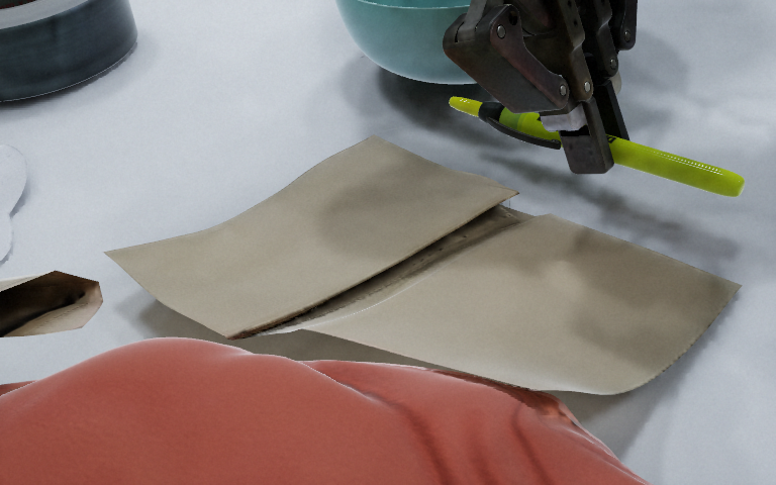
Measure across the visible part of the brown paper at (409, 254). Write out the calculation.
Actual size ≈ 23.4 cm
Endpoints: (220, 223), (725, 306)
Apparent size = √((725 − 220)² + (306 − 223)²) = 512 px
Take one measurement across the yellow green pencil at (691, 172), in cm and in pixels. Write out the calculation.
Actual size ≈ 6.2 cm
Endpoints: (610, 149), (743, 188)
Apparent size = √((743 − 610)² + (188 − 149)²) = 139 px
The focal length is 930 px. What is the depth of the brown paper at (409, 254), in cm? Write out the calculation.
Depth = focal length × actual size / apparent size = 930 × 23.4 / 512 = 42.5 cm
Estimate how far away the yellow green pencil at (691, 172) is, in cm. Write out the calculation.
Depth = focal length × actual size / apparent size = 930 × 6.2 / 139 = 41.5 cm
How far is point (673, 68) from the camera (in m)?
0.55
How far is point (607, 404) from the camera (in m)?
0.34
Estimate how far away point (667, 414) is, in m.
0.34
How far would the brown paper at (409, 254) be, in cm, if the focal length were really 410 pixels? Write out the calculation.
Depth = focal length × actual size / apparent size = 410 × 23.4 / 512 = 18.7 cm
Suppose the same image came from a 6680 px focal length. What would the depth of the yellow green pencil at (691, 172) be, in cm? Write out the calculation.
Depth = focal length × actual size / apparent size = 6680 × 6.2 / 139 = 298.0 cm
